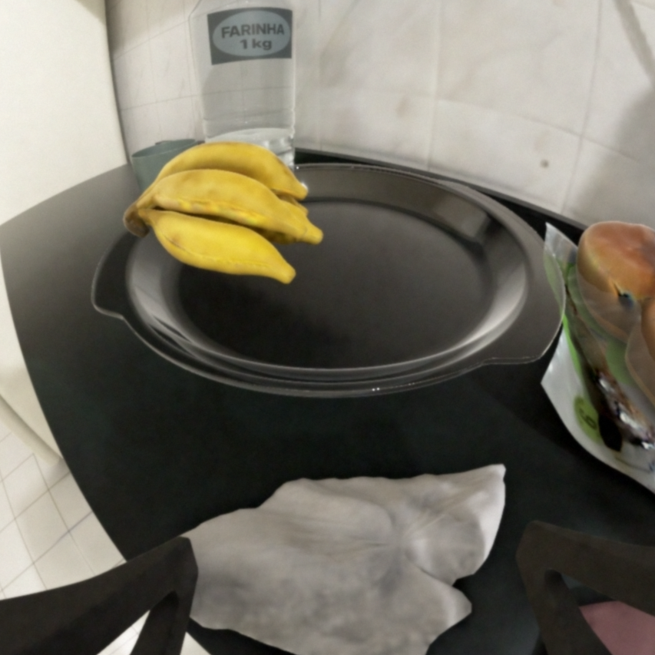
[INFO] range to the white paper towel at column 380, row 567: 0.079m
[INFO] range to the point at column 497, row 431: 0.146m
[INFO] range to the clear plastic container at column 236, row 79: 0.283m
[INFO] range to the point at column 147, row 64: 0.529m
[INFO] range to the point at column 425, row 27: 0.250m
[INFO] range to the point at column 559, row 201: 0.278m
